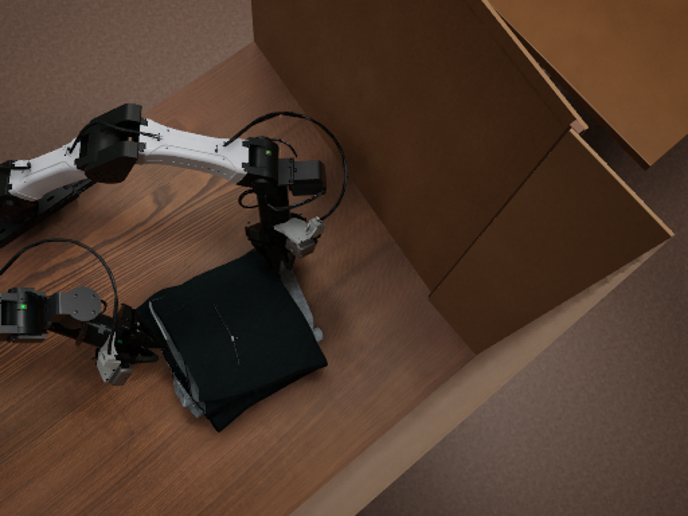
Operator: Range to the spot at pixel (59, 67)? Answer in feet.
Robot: 7.7 ft
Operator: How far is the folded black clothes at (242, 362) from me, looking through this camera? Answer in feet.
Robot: 4.3 ft
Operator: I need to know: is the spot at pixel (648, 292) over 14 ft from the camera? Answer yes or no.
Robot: no
